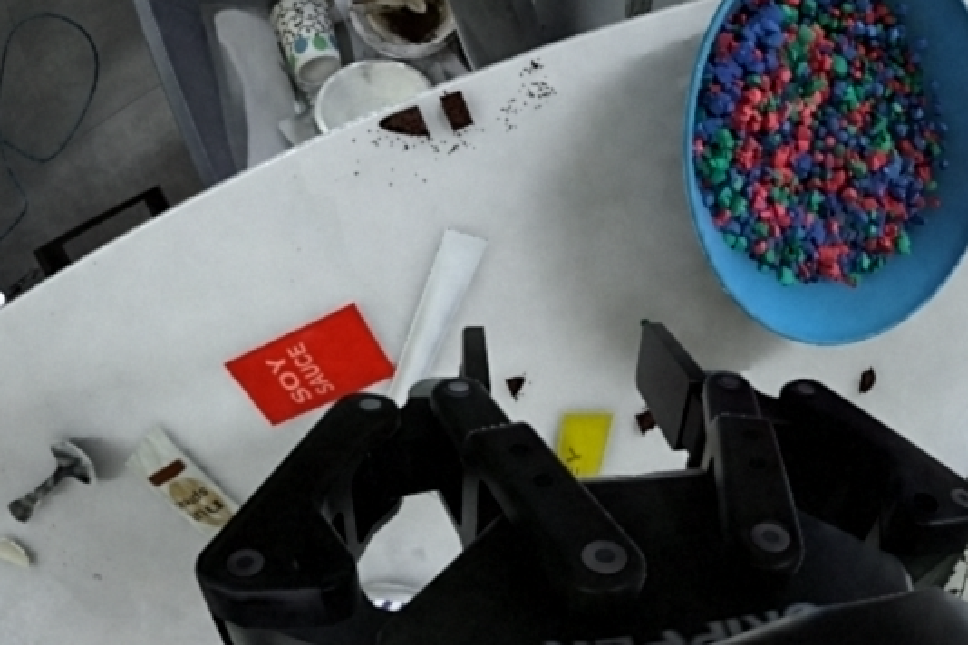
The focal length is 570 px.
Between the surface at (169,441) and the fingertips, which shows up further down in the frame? the surface at (169,441)
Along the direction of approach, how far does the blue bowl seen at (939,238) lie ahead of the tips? 49 mm
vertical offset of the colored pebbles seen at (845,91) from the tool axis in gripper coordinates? 90 mm up
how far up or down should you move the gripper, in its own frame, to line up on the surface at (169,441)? 123 mm down
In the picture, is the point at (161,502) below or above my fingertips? below
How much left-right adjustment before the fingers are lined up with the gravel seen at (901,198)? 182 mm to the right
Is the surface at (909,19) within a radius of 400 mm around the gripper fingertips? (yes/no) yes
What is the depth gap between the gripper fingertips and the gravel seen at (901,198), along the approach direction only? 60 mm
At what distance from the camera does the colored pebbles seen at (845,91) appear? 196 mm
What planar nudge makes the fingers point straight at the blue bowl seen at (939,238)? 204 mm to the right, then 30 mm up
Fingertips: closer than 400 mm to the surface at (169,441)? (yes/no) yes
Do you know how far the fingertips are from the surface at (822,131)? 160 mm
